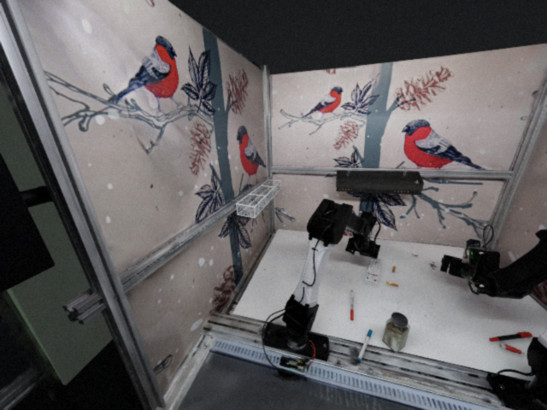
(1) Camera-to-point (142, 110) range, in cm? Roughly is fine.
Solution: 44 cm
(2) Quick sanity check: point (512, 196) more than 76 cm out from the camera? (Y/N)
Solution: Y
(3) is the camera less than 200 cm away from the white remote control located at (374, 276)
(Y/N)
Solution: Y
